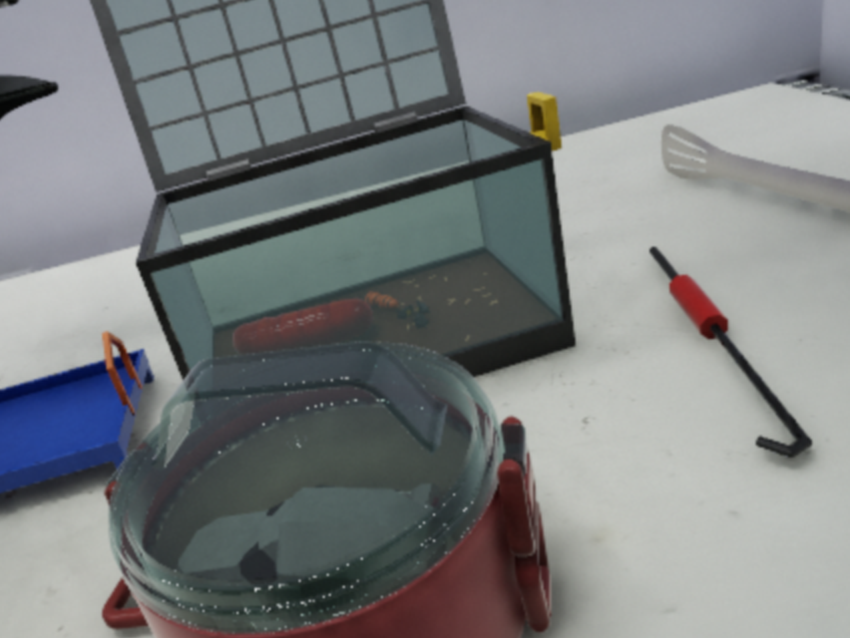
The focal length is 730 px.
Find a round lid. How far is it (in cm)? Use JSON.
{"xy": [275, 504], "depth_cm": 23.7}
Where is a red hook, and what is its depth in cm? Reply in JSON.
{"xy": [704, 311], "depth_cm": 40.9}
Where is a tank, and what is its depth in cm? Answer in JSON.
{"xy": [383, 201], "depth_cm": 38.0}
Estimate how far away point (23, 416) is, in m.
0.496
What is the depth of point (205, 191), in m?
0.500
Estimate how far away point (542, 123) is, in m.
0.406
